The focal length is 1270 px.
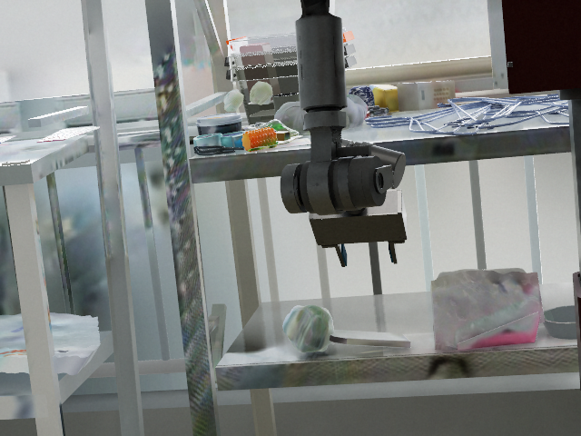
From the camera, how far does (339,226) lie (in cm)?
198.1

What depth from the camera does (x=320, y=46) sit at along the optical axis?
1.573m

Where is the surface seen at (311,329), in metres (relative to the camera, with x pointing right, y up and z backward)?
(0.042, -0.219, -2.512)

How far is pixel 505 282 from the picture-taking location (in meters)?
2.501

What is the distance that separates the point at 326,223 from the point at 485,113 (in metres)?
0.745

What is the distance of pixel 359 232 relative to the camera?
1.996 m

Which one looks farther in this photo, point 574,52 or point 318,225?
point 318,225

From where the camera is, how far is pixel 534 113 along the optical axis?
100.28 inches

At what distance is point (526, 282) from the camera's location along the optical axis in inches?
98.43

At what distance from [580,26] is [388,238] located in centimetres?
65.2

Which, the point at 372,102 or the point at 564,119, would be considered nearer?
the point at 564,119

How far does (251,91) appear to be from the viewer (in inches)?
108.16

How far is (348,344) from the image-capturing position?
8.263 ft

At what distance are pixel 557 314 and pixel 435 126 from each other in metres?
0.451

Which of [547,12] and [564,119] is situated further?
[564,119]

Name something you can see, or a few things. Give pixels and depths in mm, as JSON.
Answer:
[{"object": "grey-white pink bag", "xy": [464, 305], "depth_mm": 2492}, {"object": "flat white slab", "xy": [359, 338], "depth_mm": 2522}, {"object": "white carton", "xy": [414, 92], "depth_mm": 2841}]

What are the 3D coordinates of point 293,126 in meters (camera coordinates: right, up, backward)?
(0.007, 0.190, -2.659)

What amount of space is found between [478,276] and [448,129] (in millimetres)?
296
